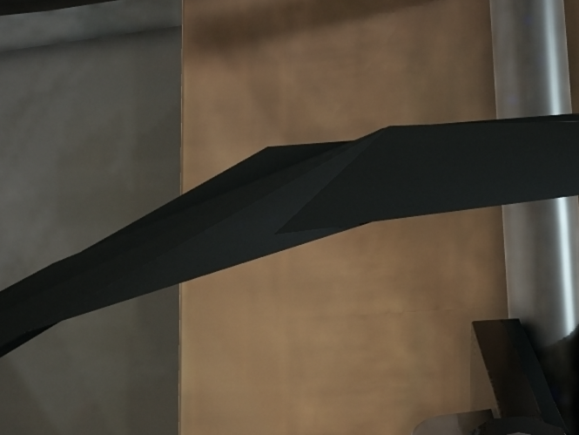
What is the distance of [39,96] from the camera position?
1.272ft

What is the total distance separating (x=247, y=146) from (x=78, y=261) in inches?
6.36

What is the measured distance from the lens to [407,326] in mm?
204

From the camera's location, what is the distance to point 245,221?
65 mm

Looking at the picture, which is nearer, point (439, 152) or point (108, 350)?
point (439, 152)

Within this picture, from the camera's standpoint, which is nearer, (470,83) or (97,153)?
(470,83)

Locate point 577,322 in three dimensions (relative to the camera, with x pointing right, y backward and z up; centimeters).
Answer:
(4.3, -16.3, -1.6)

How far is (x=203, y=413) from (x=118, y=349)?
14.8 cm

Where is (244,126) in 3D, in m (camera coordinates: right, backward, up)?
(-0.009, -0.224, 0.018)

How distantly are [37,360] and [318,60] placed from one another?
188 millimetres

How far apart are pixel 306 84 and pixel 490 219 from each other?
4.7 centimetres

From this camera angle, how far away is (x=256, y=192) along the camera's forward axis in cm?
6.5

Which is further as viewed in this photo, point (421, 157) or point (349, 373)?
point (349, 373)

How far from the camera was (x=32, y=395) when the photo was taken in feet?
1.199

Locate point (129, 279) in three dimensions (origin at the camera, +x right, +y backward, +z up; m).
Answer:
(-0.009, -0.062, -0.003)

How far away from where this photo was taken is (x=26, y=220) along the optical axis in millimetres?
380

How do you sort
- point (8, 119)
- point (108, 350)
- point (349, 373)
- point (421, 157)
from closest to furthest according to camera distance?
point (421, 157), point (349, 373), point (108, 350), point (8, 119)

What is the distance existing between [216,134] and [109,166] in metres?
0.154

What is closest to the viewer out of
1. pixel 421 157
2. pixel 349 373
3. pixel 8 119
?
pixel 421 157

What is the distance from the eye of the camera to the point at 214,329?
0.713 feet

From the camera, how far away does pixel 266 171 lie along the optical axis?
0.068 m

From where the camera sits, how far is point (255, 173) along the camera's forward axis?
68mm

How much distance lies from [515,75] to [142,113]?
0.715 ft
